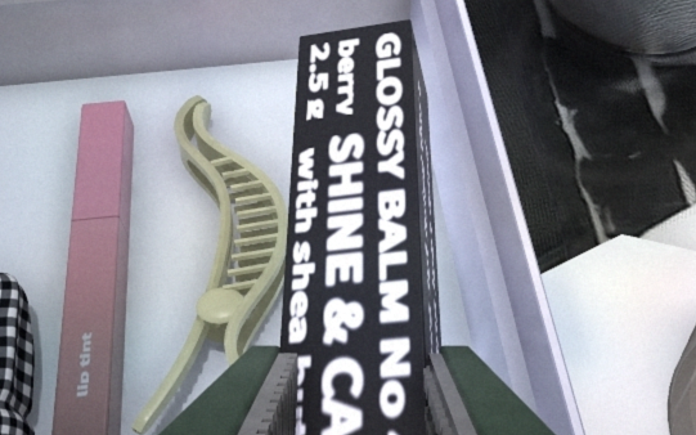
**Question:** Of pixel x=387, y=43 and pixel x=503, y=274, which lies nearer to the camera?
**Answer:** pixel x=387, y=43

**Question:** Is the distance from the camera to the pink lip gloss tube seen at x=109, y=151 greater than the distance to pixel x=427, y=274? Reply YES or NO.
**Answer:** YES

**Question:** Could you work out the distance between the pink lip gloss tube seen at x=109, y=151 and pixel x=387, y=43?
**Answer:** 109 mm

